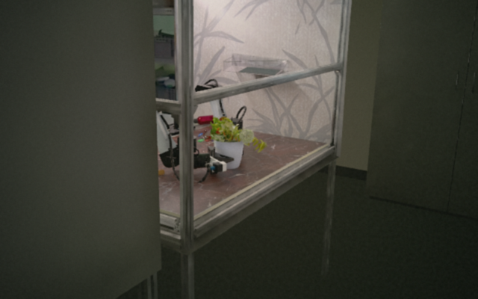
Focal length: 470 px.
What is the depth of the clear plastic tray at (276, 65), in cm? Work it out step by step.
Real size ≈ 33.8 cm
Opposite edges: (223, 65), (284, 68)
Size in the image = √((284 - 223)² + (68 - 65)²) = 61 px
Distance = focal length · real size / size in the image = 470 · 33.8 / 61 = 260.4 cm
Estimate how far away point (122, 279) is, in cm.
117.1
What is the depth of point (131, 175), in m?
1.140
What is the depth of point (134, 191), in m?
1.156
